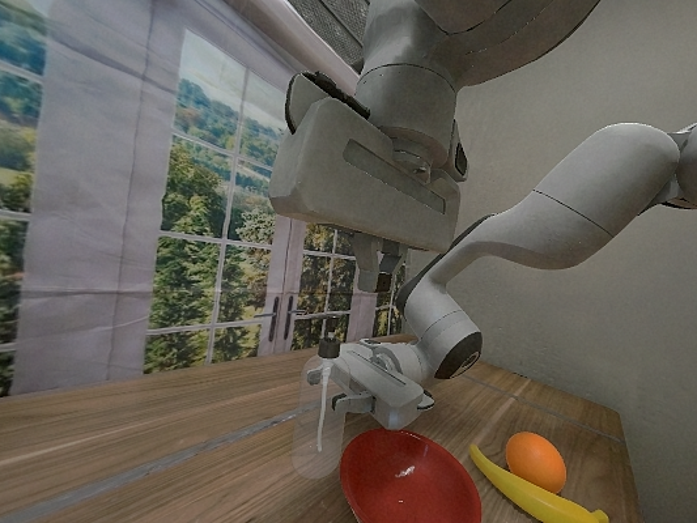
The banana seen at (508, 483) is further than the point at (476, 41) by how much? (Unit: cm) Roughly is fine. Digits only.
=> 18
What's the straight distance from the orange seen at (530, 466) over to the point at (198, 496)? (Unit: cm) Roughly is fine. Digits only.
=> 43
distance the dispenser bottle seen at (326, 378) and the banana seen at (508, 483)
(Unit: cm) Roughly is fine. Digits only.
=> 30
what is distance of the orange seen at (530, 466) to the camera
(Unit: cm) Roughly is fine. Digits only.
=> 33
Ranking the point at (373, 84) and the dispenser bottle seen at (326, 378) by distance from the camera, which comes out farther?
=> dispenser bottle seen at (326, 378)
